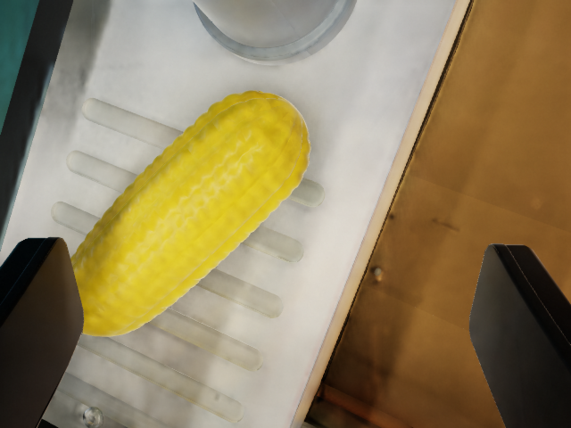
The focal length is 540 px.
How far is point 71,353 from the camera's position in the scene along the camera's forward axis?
0.10 m

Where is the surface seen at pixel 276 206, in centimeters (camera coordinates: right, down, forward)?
(-0.3, -0.2, 14.8)

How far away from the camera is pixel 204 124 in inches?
5.50

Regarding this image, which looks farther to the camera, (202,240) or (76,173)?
(76,173)

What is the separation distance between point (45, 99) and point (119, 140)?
0.103 ft

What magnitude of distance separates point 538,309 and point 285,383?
4.03 inches

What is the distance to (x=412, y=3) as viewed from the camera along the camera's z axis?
0.493ft

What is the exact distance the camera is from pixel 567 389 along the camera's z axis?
68 mm

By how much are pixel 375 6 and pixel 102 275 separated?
10.6cm

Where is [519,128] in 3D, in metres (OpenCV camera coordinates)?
(0.101, -0.037, 0.233)

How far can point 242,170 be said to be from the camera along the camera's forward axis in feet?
0.44

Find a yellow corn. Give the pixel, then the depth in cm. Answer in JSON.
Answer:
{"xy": [212, 175], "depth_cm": 13.5}

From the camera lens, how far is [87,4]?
0.577 feet

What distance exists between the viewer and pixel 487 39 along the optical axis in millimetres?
238

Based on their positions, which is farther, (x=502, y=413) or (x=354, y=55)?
(x=354, y=55)

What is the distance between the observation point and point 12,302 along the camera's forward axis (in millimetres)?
79

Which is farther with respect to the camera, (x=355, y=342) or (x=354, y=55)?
(x=355, y=342)

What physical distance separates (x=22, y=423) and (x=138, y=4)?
0.437ft
